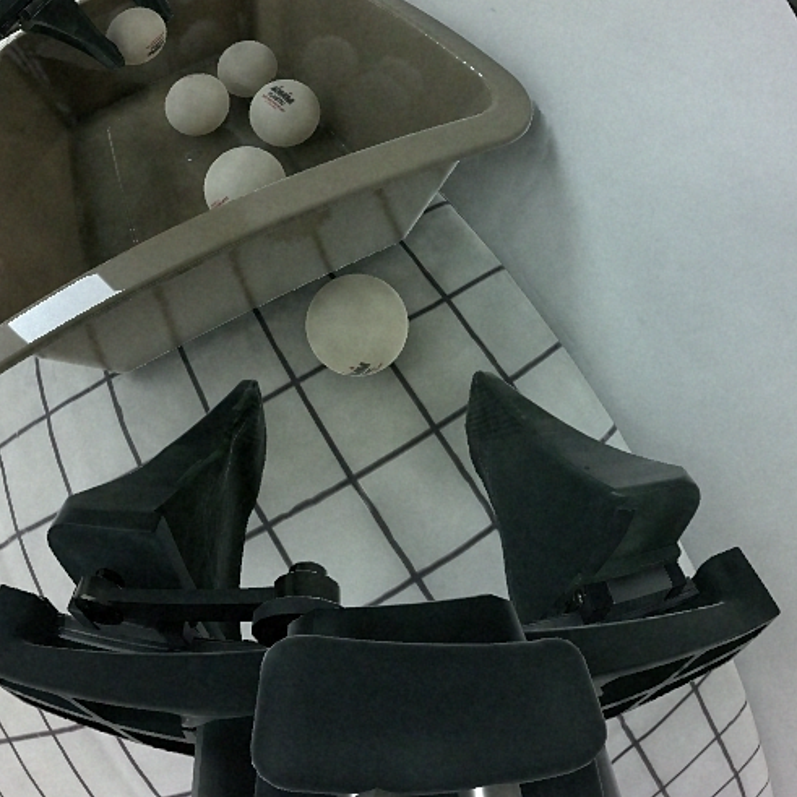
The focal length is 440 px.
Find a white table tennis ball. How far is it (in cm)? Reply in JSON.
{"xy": [359, 305], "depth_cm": 15.2}
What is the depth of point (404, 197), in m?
0.159
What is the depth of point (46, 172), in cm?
20.2
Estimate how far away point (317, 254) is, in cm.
17.2
